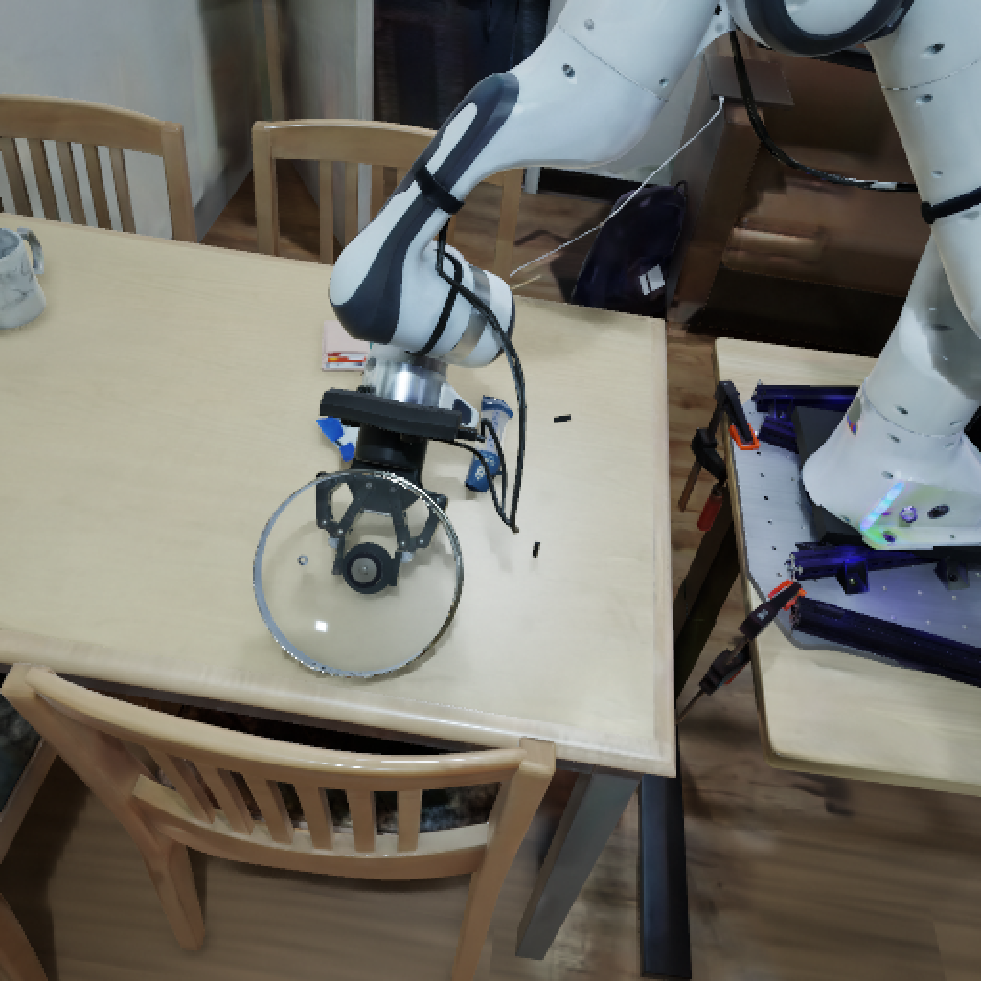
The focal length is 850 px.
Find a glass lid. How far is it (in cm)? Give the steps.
Location: (345, 547)
Endpoints: (252, 573), (463, 573)
Apparent size = 463 - 252 = 211 px
Physical size ≈ 21.1 cm
Depth = focal length × physical size / apparent size = 850 × 21.1 / 211 = 85.0 cm
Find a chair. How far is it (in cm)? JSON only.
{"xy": [91, 123], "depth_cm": 141.4}
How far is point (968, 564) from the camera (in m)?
1.00
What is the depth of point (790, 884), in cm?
151.9
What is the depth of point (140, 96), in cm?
218.9
